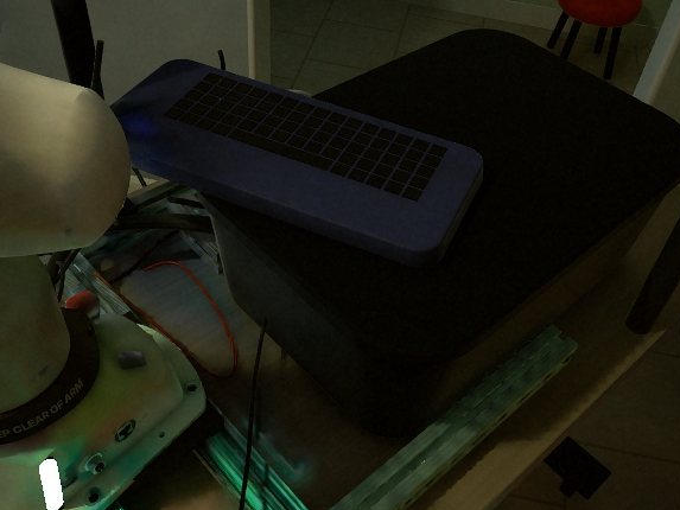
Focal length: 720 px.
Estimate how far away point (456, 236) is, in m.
0.692
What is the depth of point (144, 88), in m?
0.776
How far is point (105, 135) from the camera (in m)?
0.402
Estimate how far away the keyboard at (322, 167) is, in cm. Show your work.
True size ≈ 38.2 cm
Edges: (117, 99), (463, 214)
Apparent size = √((463 − 117)² + (214 − 99)²) = 365 px
Depth = focal length × true size ÷ apparent size = 720 × 38.2 ÷ 365 = 75.4 cm
